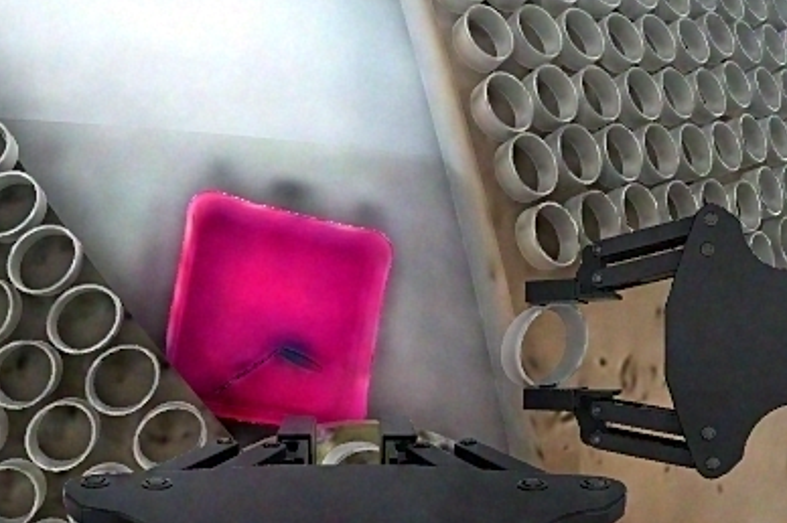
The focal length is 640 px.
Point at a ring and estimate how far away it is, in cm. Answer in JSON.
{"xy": [560, 221], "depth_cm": 32.9}
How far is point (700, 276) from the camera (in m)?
0.189
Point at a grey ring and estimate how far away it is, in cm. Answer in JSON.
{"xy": [573, 325], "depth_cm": 24.1}
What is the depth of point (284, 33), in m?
0.358
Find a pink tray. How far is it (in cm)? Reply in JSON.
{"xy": [242, 262], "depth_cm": 32.7}
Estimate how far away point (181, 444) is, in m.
0.275
